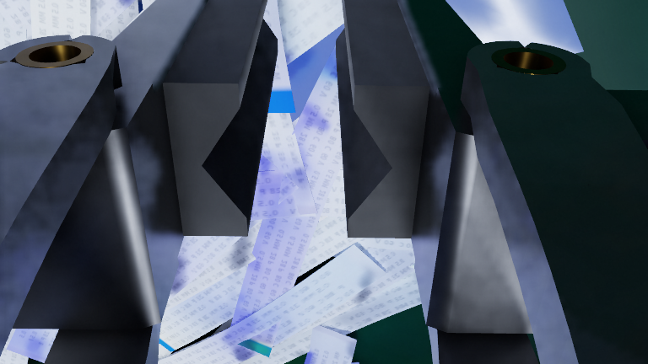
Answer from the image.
[INFO] distance camera to the point at (418, 311): 21.3 centimetres
[INFO] Euclidean the point at (334, 120)–the point at (418, 311): 8.4 centimetres
[INFO] straight-line distance the point at (233, 112) to the point at (398, 8): 3.3 centimetres
